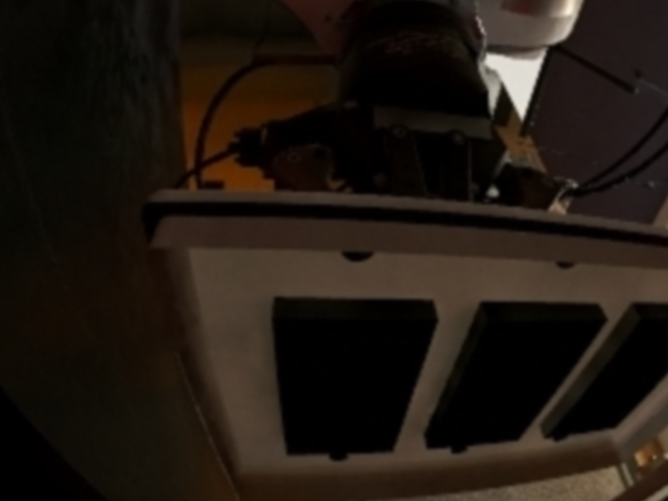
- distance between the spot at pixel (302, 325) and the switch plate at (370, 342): 1.6 cm
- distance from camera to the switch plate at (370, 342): 9.5 cm
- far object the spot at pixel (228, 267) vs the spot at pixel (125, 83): the spot at pixel (125, 83)
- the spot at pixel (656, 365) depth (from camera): 11.1 cm
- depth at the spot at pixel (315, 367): 10.1 cm
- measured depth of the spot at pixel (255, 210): 7.3 cm
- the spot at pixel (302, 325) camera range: 9.1 cm
